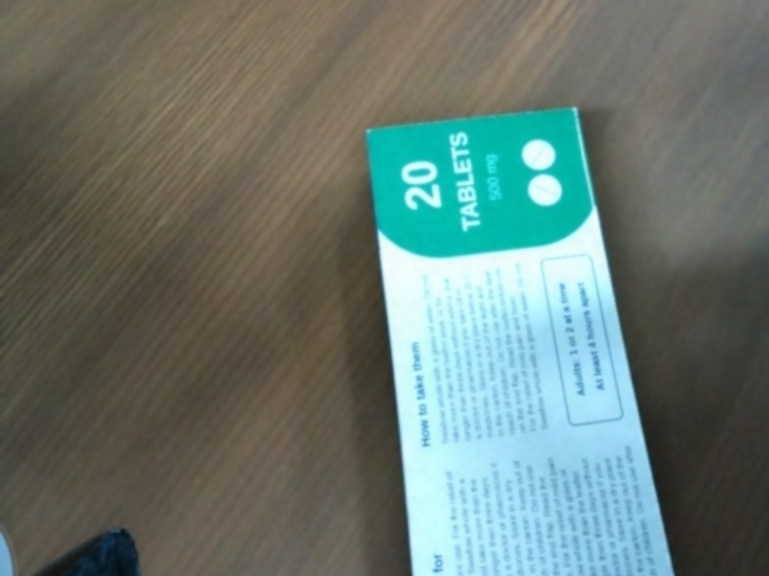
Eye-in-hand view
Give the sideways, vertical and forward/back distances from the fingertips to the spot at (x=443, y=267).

About 0.0 inches left, 0.0 inches up and 3.2 inches forward.

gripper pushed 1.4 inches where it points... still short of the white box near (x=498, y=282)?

Yes.

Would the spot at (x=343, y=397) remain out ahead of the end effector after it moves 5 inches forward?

No.

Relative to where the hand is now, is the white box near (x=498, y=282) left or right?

The white box near (x=498, y=282)? right.

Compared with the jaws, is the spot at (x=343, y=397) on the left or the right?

Left.

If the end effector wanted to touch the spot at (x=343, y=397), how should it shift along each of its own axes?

Using the gripper's own axes, the move from the fingertips to the spot at (x=343, y=397) is 1.0 inches left, 1.3 inches down and 3.4 inches forward.

